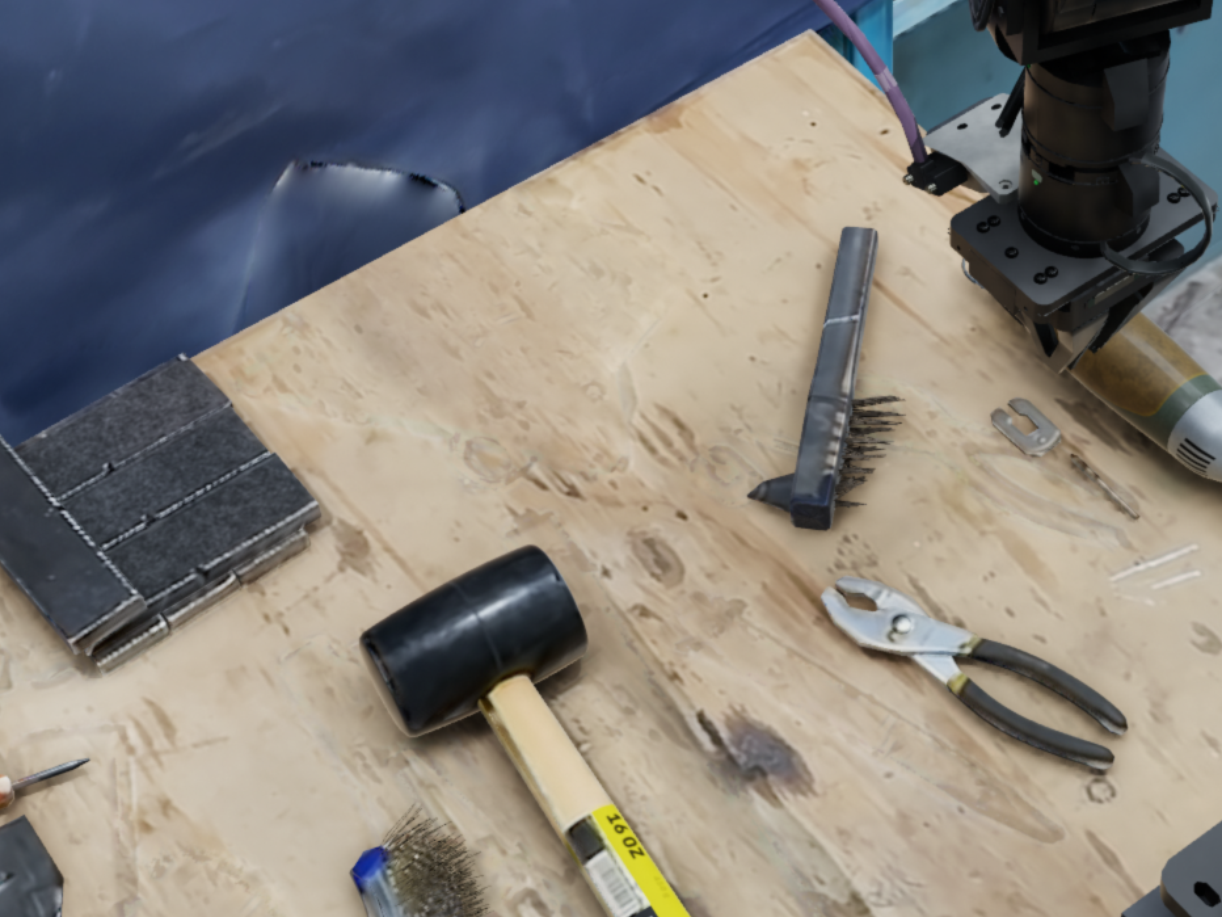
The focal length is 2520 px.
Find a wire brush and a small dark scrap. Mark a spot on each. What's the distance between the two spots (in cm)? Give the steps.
Wire brush: at (409, 887), depth ≈ 115.1 cm
Small dark scrap: at (8, 873), depth ≈ 119.5 cm
Difference in the image plane ≈ 19.1 cm
Depth difference = 119.5 − 115.1 = 4.4 cm
Total distance = √(difference in the image plane² + depth difference²) = √(19.1² + 4.4²) = 19.6 cm
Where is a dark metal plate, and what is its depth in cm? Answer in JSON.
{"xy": [154, 563], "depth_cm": 127.4}
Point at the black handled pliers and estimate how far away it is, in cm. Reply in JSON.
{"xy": [906, 625], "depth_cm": 121.2}
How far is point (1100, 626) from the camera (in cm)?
121.3
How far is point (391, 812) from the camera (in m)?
1.194
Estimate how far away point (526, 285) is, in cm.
139.5
